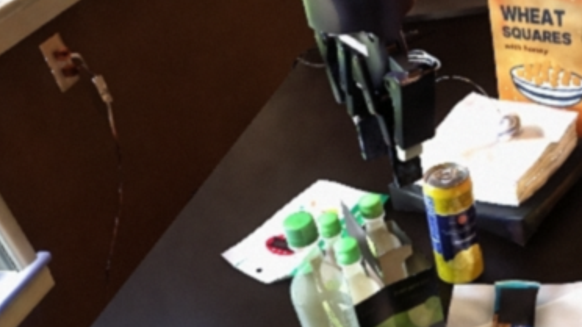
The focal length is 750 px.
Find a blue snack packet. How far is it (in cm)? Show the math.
Location: (517, 302)
Edges: (493, 323), (534, 326)
Span in the image = √((534 - 493)² + (326 - 323)²) = 41 px
Actual span ≈ 4.5 cm
Depth = focal length · actual span / span in the image = 750 · 4.5 / 41 = 82.3 cm
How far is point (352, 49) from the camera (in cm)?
52.8
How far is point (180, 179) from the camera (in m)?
2.156
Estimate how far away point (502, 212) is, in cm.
96.8
